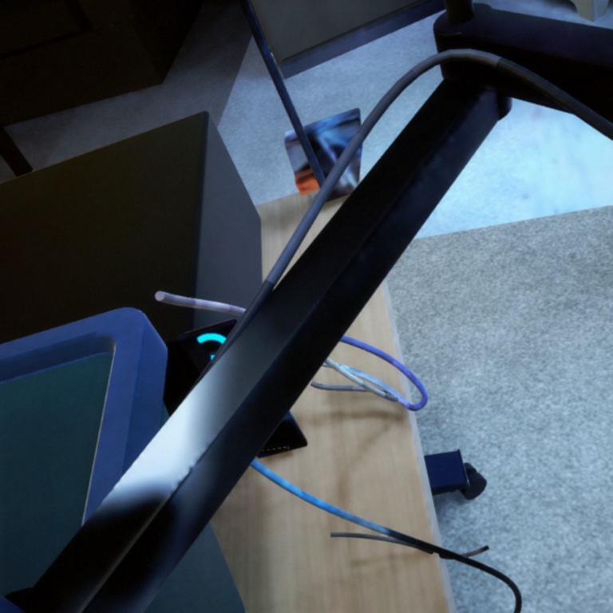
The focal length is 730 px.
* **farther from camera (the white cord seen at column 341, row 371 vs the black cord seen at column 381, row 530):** the white cord
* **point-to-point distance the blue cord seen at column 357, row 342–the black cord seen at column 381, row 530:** 0.206 m
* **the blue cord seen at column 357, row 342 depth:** 0.536 m
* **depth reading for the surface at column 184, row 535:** 0.224 m
